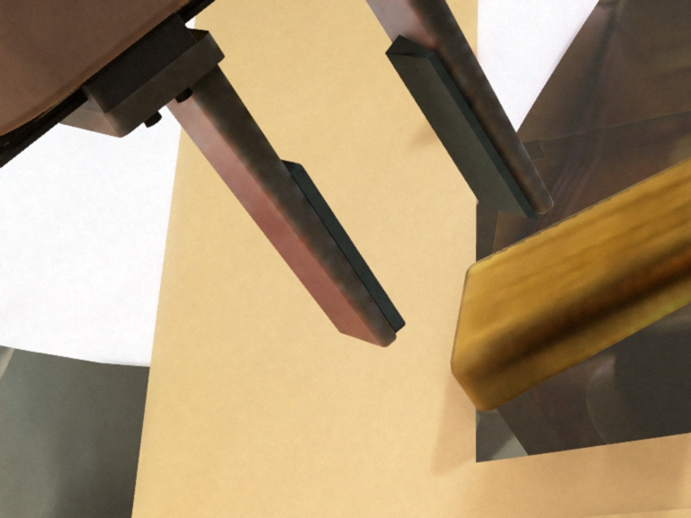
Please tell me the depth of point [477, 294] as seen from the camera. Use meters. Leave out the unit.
0.724
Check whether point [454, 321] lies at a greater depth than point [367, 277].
Yes
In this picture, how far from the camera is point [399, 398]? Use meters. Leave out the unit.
0.739
